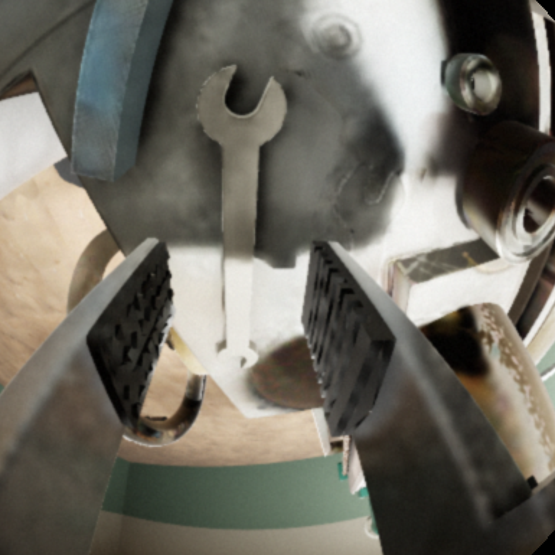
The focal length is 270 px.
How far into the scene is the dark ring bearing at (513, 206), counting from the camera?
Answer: About 6.4 centimetres.
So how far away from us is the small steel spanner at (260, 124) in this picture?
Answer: About 6.0 centimetres.
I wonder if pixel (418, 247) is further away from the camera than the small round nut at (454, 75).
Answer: yes
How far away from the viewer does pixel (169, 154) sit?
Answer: Estimated at 6.7 centimetres.
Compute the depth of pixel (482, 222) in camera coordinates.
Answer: 7.6 centimetres from the camera.
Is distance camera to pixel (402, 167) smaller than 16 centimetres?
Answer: yes
